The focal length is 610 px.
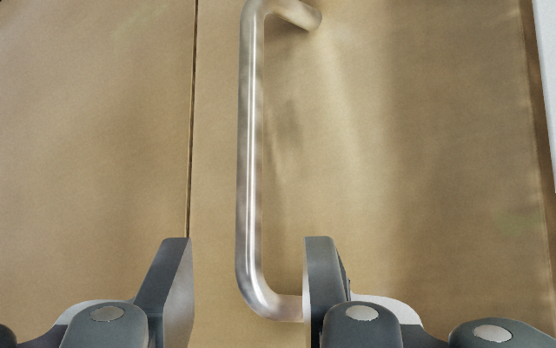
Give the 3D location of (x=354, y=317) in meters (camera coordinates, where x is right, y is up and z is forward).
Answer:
(0.012, -0.022, 0.094)

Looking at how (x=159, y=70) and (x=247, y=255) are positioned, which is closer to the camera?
(x=247, y=255)

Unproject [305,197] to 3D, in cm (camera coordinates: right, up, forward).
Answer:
(0.9, -0.8, 20.8)

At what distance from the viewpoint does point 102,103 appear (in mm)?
344

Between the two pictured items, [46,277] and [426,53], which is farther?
[46,277]

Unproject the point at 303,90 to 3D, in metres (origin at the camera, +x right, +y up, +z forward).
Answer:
(0.009, 0.030, 0.218)

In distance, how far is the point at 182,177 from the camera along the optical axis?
0.27 m

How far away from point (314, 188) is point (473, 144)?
59mm

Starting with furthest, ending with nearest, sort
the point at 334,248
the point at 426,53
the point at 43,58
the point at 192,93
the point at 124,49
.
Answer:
the point at 43,58 > the point at 124,49 > the point at 192,93 > the point at 426,53 > the point at 334,248

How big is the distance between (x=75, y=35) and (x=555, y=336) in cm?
34.3

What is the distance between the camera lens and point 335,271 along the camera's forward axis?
0.386 feet

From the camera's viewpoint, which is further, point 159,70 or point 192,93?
point 159,70

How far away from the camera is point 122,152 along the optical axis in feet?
1.03

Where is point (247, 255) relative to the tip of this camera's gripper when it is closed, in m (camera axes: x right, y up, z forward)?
(-0.002, 0.001, 0.033)

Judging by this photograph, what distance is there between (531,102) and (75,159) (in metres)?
0.27

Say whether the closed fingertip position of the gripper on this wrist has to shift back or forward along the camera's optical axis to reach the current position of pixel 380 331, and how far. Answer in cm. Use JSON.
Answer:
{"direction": "back", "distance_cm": 5.1}

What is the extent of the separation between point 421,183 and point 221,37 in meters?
0.13

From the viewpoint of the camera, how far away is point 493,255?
154 millimetres

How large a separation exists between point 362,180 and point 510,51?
0.187 feet

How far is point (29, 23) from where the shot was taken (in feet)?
1.53

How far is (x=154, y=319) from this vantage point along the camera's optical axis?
10.3 cm

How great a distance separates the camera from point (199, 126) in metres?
0.26

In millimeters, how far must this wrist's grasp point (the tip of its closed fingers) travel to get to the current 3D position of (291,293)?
65

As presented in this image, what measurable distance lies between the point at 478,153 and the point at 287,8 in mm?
84

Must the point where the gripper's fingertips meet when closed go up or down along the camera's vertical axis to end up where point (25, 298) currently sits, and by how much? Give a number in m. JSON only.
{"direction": "down", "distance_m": 0.052}

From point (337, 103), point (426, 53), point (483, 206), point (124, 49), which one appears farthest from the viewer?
point (124, 49)

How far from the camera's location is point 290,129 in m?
0.22
